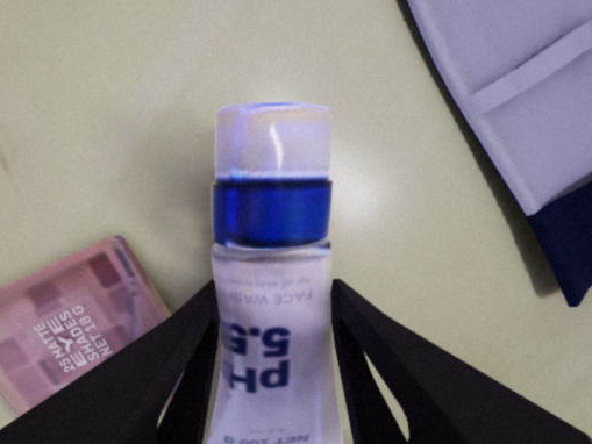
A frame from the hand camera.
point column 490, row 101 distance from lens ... 148 millimetres.
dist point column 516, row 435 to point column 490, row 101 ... 146 millimetres.
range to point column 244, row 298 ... 90 millimetres.
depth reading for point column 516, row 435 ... 43 millimetres.
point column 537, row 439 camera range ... 43 millimetres.
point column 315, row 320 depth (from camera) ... 101 millimetres.
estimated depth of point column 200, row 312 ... 80 millimetres.
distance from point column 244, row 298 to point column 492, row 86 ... 147 millimetres.
